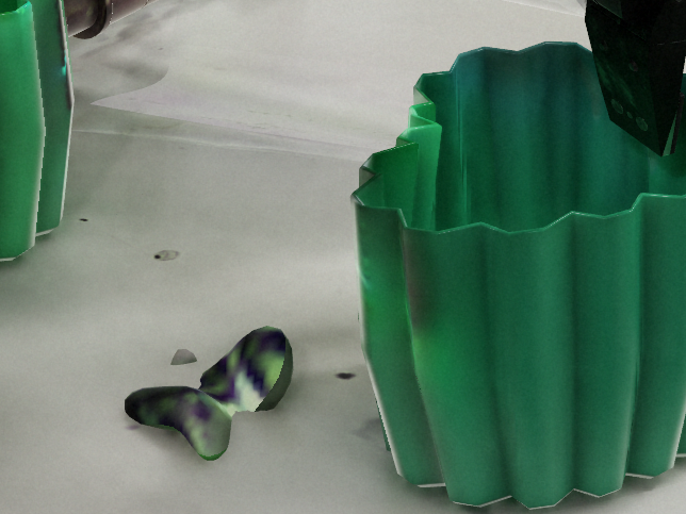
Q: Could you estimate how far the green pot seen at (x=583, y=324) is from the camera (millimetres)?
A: 924 mm
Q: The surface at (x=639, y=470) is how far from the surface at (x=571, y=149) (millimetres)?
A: 127 mm
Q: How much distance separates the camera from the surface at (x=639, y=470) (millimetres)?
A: 968 mm
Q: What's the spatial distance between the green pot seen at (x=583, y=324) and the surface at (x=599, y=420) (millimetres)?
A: 34 mm
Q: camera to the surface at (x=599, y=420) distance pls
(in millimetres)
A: 940 mm
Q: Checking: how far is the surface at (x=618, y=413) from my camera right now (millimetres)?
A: 939 mm
